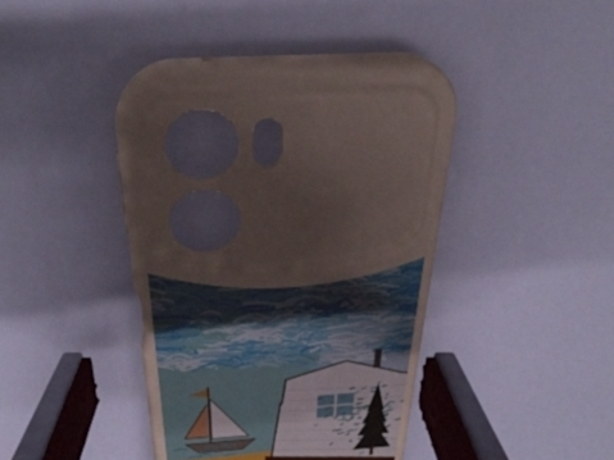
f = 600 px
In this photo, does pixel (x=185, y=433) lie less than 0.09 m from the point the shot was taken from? nope
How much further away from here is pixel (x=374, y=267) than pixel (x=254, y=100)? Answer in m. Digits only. 0.028
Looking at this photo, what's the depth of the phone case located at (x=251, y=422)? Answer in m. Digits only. 0.180
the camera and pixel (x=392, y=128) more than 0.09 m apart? yep
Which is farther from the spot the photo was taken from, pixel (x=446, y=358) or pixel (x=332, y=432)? pixel (x=332, y=432)
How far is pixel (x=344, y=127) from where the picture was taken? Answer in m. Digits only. 0.141
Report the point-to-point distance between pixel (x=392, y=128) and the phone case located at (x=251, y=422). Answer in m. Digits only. 0.097
